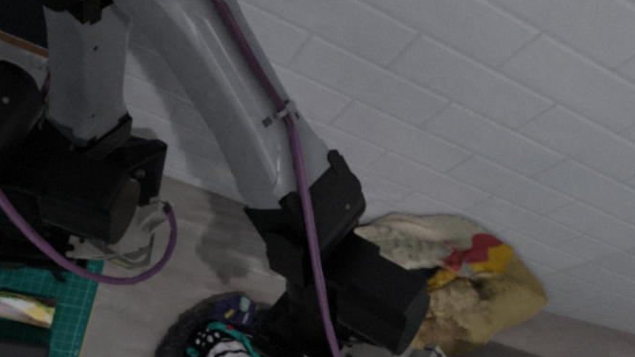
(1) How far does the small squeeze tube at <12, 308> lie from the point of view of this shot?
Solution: Its depth is about 64.1 centimetres.
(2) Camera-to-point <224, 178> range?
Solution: Approximately 103.1 centimetres.
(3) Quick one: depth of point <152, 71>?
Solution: 79.1 centimetres, roughly.
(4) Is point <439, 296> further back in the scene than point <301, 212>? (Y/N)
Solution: Y.
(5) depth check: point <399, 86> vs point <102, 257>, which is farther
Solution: Point <399, 86> lies farther out.
